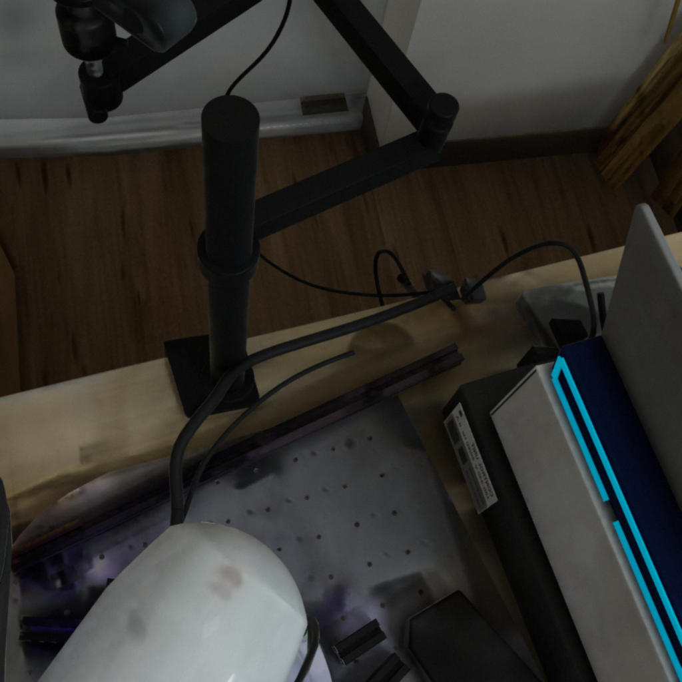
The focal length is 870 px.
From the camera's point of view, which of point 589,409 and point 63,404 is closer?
point 589,409

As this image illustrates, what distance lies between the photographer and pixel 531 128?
1.955 meters

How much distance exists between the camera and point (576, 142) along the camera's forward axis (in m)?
2.039

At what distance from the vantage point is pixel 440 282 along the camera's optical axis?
3.086 ft

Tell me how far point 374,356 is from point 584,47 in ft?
3.514

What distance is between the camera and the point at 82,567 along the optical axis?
818 millimetres

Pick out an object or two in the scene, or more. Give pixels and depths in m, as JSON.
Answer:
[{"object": "white box", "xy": [583, 576], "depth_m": 0.734}]

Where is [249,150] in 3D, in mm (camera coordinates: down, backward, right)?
(-116, -528, -56)

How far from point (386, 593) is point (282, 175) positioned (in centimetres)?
129.1

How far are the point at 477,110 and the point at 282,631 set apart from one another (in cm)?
157.5

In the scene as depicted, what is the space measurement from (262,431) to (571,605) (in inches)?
13.31

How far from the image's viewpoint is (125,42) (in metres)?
0.611

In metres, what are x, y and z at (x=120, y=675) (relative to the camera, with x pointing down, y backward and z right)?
(0.157, -0.408, -0.103)

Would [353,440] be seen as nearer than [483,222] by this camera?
Yes

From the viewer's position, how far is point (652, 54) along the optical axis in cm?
178.2

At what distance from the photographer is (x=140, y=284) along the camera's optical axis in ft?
5.966

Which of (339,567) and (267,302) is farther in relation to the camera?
(267,302)

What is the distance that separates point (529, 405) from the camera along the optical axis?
29.40 inches
